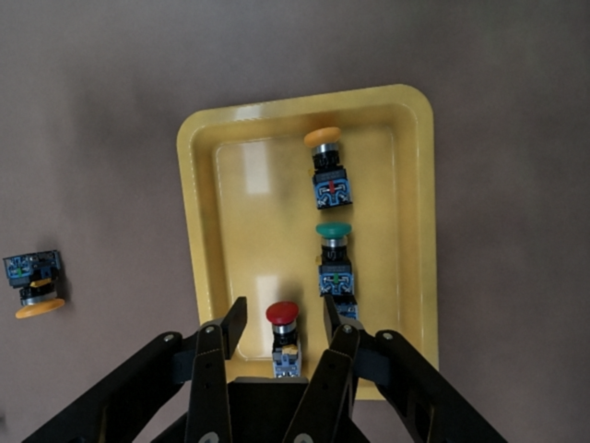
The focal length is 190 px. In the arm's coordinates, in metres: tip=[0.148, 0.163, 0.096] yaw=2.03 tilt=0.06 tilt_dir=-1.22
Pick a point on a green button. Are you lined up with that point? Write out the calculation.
Green button: pixel (337, 264)
Going straight down, the gripper lands at: (294, 268)
Gap right in the picture ≈ 0.048 m
Gap up in the picture ≈ 0.016 m
Picture right, in the arm's axes = (cos(yaw), sin(yaw)) = (cos(2.03), sin(2.03)) = (-0.443, 0.896)
Picture up, in the arm's axes = (-sin(yaw), cos(yaw)) = (-0.896, -0.443)
Move = gap right · picture right + gap up · picture up = 0.048 · (-0.443, 0.896) + 0.016 · (-0.896, -0.443) = (-0.036, 0.036) m
Target = tip + move = (0.148, 0.163) + (-0.036, 0.036) = (0.112, 0.199) m
Length of the move = √((-0.036)² + 0.036²) = 0.051 m
Lined up (within 0.02 m)? 0.051 ≥ 0.02, so no
